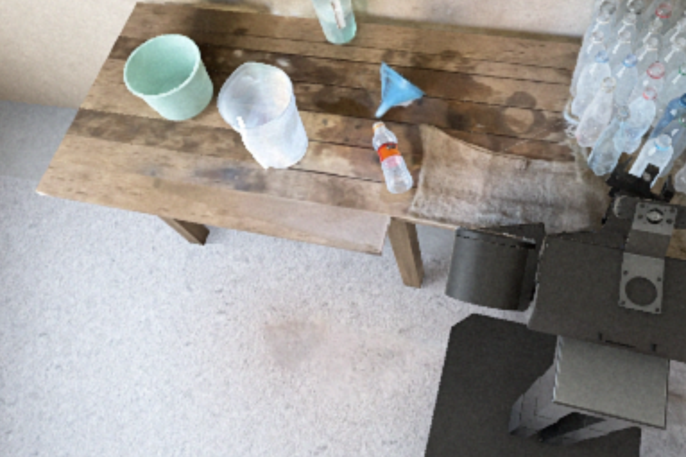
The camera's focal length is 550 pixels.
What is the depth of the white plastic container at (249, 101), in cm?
138.0
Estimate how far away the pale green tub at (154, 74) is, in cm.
152.4
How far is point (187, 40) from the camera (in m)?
1.541
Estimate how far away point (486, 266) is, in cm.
77.4
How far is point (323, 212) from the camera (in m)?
1.440
